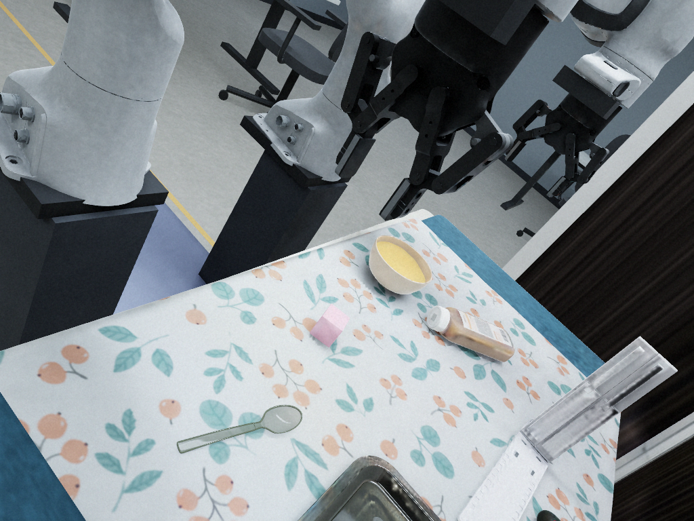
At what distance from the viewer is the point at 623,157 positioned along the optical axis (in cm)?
147.9

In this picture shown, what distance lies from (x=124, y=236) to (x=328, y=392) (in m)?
0.348

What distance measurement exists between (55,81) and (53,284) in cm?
25.5

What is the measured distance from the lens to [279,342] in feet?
2.015

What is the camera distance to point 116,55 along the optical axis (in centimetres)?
49.9

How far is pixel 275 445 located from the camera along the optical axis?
0.502 meters

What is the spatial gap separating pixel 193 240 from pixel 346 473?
0.922 metres

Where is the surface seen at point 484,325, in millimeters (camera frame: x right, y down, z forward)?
(242, 115, 858)

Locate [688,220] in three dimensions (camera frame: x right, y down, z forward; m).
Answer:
(0.858, -0.101, 1.231)

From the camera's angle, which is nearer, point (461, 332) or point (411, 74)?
point (411, 74)

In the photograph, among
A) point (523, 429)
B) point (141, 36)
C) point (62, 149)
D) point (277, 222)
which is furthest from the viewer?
point (277, 222)

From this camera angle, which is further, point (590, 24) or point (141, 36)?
point (590, 24)

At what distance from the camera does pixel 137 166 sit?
2.013 ft

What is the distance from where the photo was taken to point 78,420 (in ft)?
1.365

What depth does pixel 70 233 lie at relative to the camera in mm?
590

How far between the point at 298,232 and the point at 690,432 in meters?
0.924

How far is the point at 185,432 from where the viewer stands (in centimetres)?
46.0
